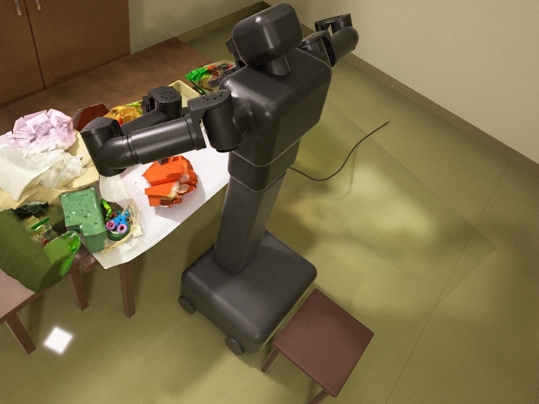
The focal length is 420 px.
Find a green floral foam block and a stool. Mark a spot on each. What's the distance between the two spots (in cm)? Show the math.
Green floral foam block: pixel (79, 205), depth ≈ 136.0 cm
Stool: pixel (336, 353), depth ≈ 160.8 cm
Offset in the image plane ≈ 104.2 cm
Depth offset = 160.8 − 136.0 = 24.8 cm
Total distance = √(offset in the image plane² + depth offset²) = √(104.2² + 24.8²) = 107.1 cm
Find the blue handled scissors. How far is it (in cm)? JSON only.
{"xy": [121, 224], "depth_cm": 143.5}
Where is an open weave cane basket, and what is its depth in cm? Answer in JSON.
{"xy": [118, 243], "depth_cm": 138.2}
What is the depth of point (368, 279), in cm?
225.6
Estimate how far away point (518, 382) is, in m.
2.072
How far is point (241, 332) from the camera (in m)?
1.692
